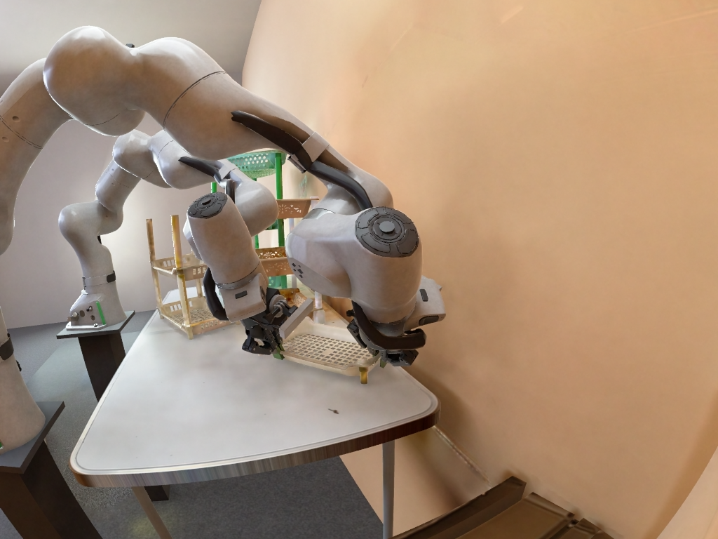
Prompt: I'd like the distance from the camera to the spot at pixel (1, 177). Give it in meters. Number only.
Response: 0.271

Prompt: What is the depth value of the cream tray @ (366, 364) (meters)? Number only.
Response: 0.580

Prompt: The spot at pixel (374, 347) closer than the spot at pixel (226, 323)?
Response: yep

Prompt: Which is further off, the spot at pixel (95, 217) or the spot at pixel (181, 142)?
Response: spot at pixel (95, 217)

